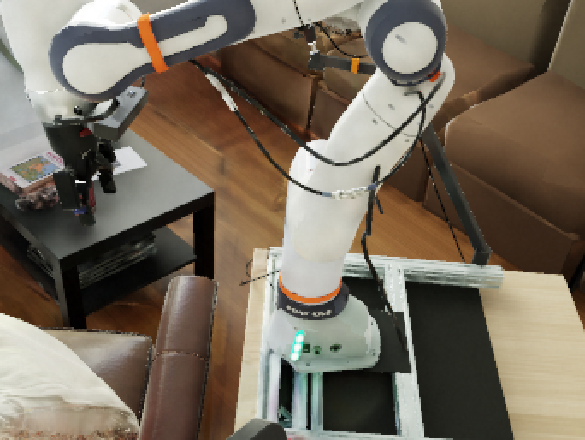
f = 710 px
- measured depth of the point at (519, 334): 1.5 metres
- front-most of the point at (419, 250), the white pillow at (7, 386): The white pillow at (7, 386)
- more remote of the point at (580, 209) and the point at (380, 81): The point at (580, 209)
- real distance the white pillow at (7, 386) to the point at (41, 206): 1.1 metres
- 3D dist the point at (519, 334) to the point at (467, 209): 0.3 metres
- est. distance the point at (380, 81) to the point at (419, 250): 1.9 metres
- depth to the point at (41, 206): 2.1 metres
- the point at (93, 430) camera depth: 1.3 metres
